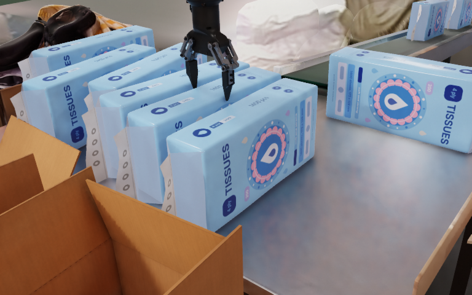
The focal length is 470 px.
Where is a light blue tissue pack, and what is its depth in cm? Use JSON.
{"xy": [208, 189], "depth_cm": 73.0}
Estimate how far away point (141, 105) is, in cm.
88.8
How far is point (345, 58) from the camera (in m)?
1.076
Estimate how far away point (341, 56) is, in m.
1.083
